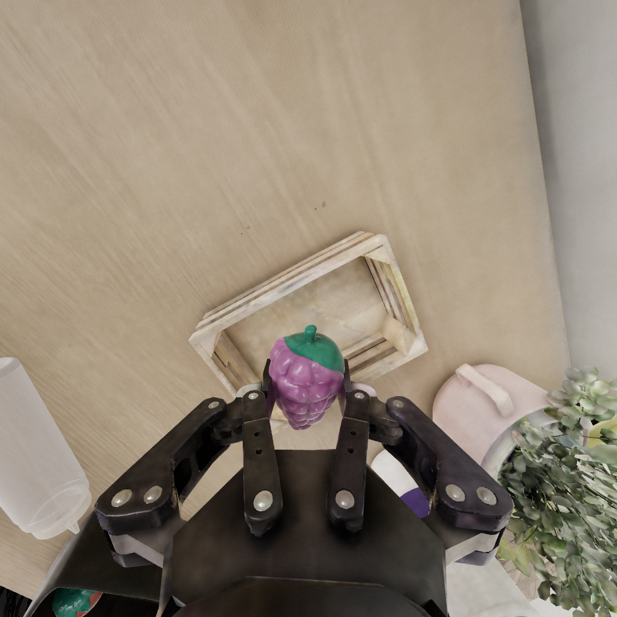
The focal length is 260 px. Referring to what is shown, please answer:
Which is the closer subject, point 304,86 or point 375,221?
point 304,86

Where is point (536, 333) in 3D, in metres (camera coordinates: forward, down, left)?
(0.314, 0.030, -0.282)

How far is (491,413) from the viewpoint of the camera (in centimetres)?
24.3

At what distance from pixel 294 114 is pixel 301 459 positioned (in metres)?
0.233

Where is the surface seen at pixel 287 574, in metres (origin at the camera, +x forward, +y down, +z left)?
(0.069, 0.071, 0.005)

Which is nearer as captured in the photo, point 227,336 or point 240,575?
point 240,575

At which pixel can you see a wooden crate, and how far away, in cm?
(344, 276), 24.5 cm

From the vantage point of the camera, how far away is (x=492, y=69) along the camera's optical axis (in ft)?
0.694

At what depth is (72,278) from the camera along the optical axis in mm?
211

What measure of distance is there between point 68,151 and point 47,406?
22.5cm

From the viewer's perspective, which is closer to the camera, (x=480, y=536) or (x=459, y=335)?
(x=480, y=536)

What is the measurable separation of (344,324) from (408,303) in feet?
0.248

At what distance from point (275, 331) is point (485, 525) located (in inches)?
7.70

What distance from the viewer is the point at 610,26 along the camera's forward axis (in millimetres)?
183

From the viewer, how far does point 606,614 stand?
0.623 ft

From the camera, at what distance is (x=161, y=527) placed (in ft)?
0.280

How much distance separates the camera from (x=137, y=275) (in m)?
0.218

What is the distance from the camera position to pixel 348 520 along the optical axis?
0.250 feet
